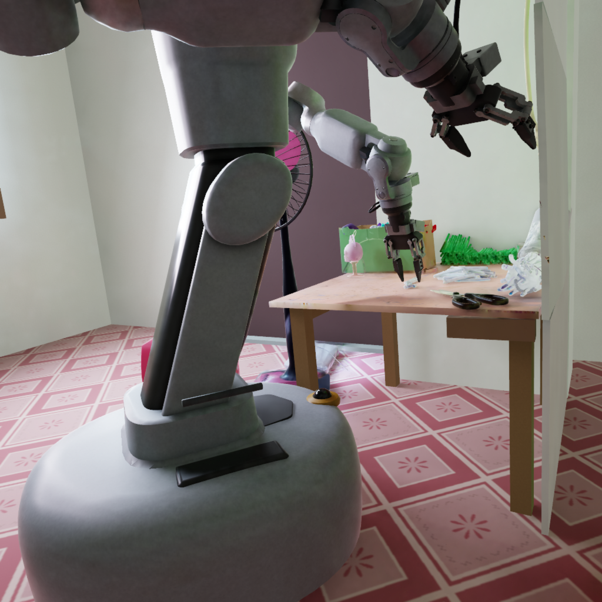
How far from the black handled scissors at (x=497, y=300) is the surface at (x=36, y=471)?
a: 293.8 cm
b: 49.1 cm
c: 89.1 cm
d: 161.8 cm
c: 89.1 cm
How far from the surface at (x=266, y=562) is the surface at (x=287, y=495)?
a: 41.1 cm
b: 4.6 cm
c: 19.9 cm
d: 9.6 cm
d: 9.6 cm
How far from the surface at (x=440, y=292) is the surface at (x=185, y=340)?
a: 21.1 cm
b: 35.0 cm
c: 58.1 cm
c: 58.1 cm
